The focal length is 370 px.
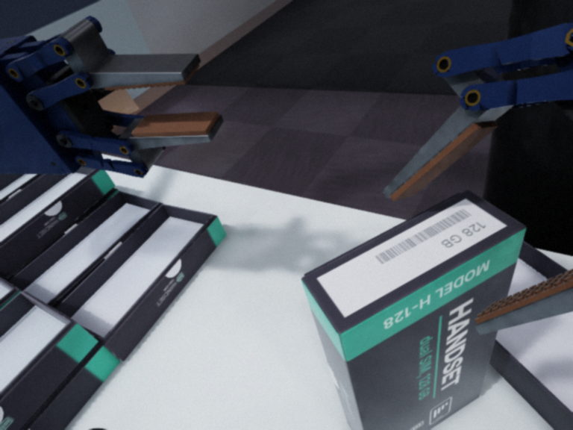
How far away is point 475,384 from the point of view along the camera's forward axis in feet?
0.94

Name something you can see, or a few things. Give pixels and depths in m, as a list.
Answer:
- dark box [360,305]: 0.168 m
- open box [106,294]: 0.474 m

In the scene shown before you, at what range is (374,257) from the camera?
7.34 inches

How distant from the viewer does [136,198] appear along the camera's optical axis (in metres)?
0.58

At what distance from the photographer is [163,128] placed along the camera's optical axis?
229mm

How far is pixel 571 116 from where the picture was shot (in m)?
0.13

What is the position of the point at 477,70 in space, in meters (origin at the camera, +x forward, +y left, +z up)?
(0.143, -0.073, 0.055)

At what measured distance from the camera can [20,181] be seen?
2.194 feet

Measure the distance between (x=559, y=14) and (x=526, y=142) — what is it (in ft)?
0.48

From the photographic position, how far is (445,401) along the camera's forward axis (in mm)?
275

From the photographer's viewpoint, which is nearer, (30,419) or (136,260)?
(30,419)

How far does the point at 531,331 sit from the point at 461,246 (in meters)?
0.21

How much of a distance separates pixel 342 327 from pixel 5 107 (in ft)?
0.78

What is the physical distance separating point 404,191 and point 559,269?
0.25 metres

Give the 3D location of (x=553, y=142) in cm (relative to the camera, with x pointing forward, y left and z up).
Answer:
(42.9, -30.6, 8.3)

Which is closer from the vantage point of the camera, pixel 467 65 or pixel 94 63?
pixel 467 65

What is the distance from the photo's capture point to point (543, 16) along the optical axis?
366mm

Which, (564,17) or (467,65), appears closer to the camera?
(467,65)
